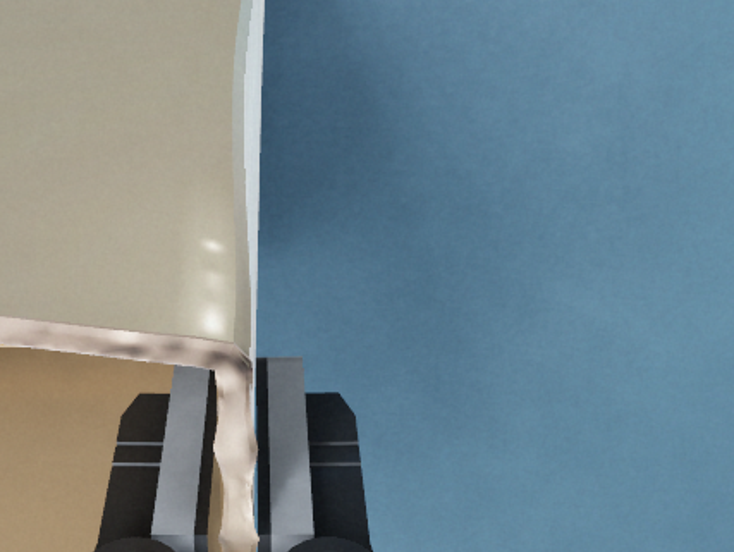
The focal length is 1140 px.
Operator: What depth would a depth sensor at the camera report for pixel x=236, y=446? Answer in a sentence.
Robot: Pixel x=236, y=446 appears at a camera distance of 121 millimeters.
Operator: Guess how far pixel x=133, y=446 is from the lens. Answer in a sentence.
Robot: The range from the camera to pixel x=133, y=446 is 149 millimeters.
Operator: Relative to the camera, is pixel x=380, y=516 farther off than pixel x=643, y=190?
Robot: yep
Operator: Quick one: depth of pixel x=659, y=160? Answer in a sentence.
Robot: Along the camera's viewing axis, pixel x=659, y=160 is 326 millimeters out.
Operator: Give me the range from the camera to pixel x=73, y=279. Answer in a sentence.
Robot: The depth at pixel x=73, y=279 is 118 millimeters.
Operator: how far away is pixel x=267, y=324 from the camera in this shot
Answer in a sentence.
Robot: Measured from the camera, pixel x=267, y=324 is 349 millimeters away.
